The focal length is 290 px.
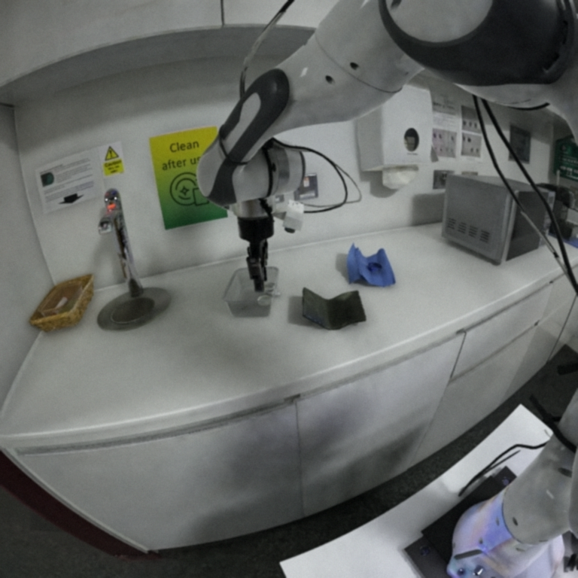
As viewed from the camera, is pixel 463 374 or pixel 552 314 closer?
pixel 463 374

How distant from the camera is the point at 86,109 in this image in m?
0.578

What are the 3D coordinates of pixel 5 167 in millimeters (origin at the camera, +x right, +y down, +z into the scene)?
(-770, -330, 475)

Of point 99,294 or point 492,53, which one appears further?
point 99,294

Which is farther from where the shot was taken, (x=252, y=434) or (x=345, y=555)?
(x=252, y=434)

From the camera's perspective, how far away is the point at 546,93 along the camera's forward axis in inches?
3.97

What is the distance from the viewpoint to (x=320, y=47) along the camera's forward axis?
208 mm

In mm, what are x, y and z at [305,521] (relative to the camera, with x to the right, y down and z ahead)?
(65, 933, 909)

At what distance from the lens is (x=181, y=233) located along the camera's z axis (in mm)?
853

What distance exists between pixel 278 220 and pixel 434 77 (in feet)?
2.959

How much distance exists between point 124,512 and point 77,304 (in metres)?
0.559

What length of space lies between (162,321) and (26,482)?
0.546 meters

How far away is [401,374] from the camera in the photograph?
1.909 feet

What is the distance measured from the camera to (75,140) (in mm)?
606

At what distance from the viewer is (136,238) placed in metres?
0.805

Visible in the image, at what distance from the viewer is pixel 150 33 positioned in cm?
36.9

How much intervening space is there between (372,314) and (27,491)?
0.950 metres
